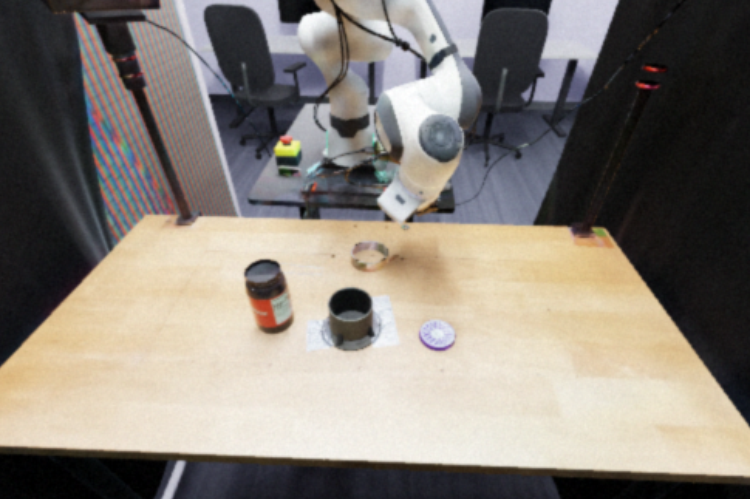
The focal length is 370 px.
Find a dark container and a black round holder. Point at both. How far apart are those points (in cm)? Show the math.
Dark container: pixel (272, 312), depth ≈ 64.1 cm
Black round holder: pixel (354, 323), depth ≈ 63.0 cm
Difference in the image plane ≈ 14.3 cm
Depth difference = 64.1 - 63.0 = 1.1 cm
Straight-line distance = √(difference in the image plane² + depth difference²) = √(14.3² + 1.1²) = 14.3 cm
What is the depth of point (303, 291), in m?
0.771
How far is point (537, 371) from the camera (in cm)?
62.8
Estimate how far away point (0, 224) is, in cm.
64.5
